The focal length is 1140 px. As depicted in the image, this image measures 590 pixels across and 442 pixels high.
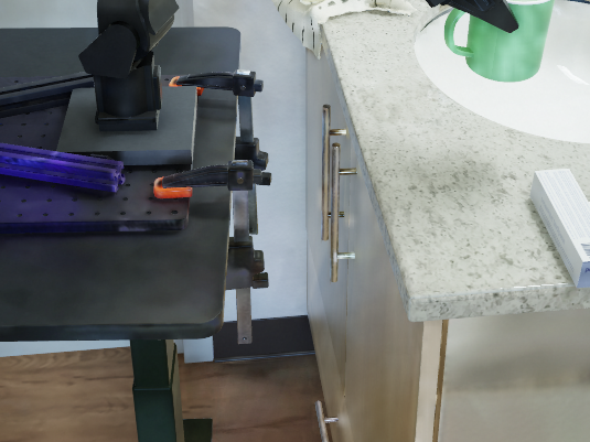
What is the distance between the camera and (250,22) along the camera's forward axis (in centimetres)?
178.8

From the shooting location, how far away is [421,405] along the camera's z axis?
1089 mm

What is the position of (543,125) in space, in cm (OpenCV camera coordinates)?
(32.1, -12.4, 146.4)

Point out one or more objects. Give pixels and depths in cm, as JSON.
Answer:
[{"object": "white long box", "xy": [555, 190], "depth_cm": 104.8}]

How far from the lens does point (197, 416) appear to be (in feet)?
6.729

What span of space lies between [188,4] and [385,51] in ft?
1.642

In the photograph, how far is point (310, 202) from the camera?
6.214 ft

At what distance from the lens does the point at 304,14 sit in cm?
144.2

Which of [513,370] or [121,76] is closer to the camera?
[513,370]

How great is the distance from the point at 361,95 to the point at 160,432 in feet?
1.726

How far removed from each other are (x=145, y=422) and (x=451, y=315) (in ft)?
1.992

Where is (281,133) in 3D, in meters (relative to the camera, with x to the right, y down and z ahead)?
(-0.022, -0.146, 1.911)

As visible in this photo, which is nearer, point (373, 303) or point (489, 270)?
point (489, 270)

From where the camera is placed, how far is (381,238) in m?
1.229

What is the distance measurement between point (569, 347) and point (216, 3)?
91.6cm

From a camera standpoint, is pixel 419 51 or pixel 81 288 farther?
pixel 419 51

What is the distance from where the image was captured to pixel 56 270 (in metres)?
1.077

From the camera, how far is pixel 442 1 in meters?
0.964
